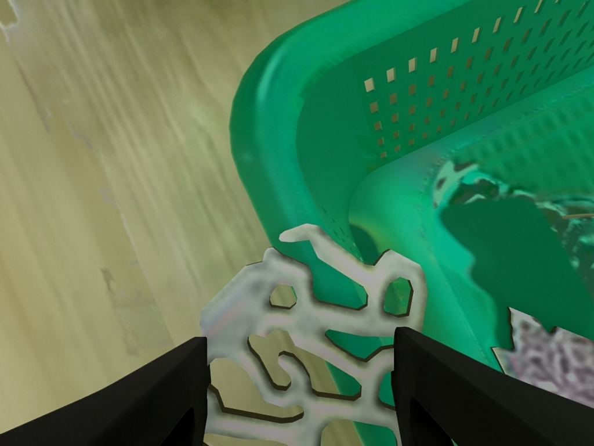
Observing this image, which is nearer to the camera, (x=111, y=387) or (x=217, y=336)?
(x=111, y=387)

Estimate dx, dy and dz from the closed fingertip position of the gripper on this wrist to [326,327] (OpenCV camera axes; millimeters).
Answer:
(6, -7, -2)

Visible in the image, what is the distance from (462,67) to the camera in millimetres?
161

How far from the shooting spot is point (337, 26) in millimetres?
126

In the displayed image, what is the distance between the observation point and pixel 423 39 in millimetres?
136

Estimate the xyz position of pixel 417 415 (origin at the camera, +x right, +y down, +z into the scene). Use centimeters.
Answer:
(2.2, 3.5, 7.7)

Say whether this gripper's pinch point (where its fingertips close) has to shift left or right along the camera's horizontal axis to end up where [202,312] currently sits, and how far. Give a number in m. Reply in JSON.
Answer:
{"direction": "left", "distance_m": 0.021}

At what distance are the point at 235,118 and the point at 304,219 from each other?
36 mm

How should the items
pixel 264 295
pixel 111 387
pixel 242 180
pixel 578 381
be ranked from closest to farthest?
pixel 111 387
pixel 264 295
pixel 242 180
pixel 578 381

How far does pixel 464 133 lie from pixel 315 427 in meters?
0.172

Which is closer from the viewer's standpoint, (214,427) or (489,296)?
(214,427)

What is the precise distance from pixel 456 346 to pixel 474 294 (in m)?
0.027

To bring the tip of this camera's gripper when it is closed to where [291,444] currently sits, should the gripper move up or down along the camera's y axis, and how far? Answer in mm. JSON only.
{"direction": "down", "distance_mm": 18}

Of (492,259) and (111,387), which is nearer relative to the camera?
(111,387)

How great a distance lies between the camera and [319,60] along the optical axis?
0.411 ft

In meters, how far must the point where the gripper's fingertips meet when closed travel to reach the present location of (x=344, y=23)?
0.096

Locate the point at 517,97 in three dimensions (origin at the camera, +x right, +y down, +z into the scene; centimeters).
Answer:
(10.9, -6.2, 20.9)

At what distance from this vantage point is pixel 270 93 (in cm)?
12.4

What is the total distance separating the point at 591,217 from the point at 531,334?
0.216 feet

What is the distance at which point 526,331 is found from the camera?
198 mm

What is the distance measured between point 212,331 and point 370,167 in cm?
13.7

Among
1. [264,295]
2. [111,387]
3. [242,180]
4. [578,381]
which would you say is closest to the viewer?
[111,387]

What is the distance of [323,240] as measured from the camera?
0.292 ft

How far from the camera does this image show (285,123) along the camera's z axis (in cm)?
12.3

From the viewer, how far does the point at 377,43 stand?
0.128 metres

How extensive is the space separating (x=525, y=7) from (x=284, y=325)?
0.451 ft

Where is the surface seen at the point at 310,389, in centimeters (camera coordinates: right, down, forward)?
(0.3, 3.5, 8.9)
